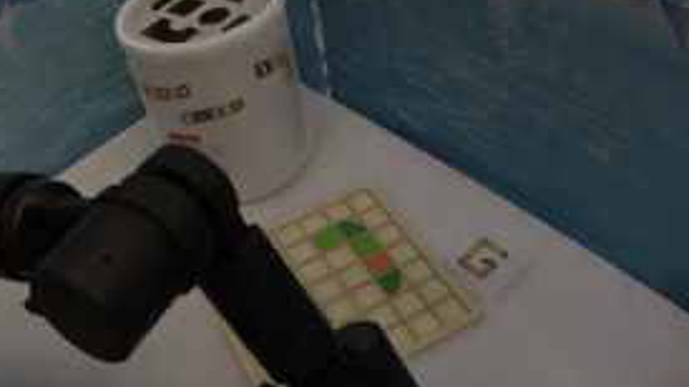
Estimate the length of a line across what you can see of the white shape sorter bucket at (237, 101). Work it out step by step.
Actual size ~ 16.6 cm
Edges: (156, 137), (301, 97)
Size in the image = sqrt((301 - 156)**2 + (137 - 97)**2) = 150 px
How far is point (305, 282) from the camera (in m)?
0.741
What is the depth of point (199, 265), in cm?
34.3
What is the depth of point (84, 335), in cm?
32.4
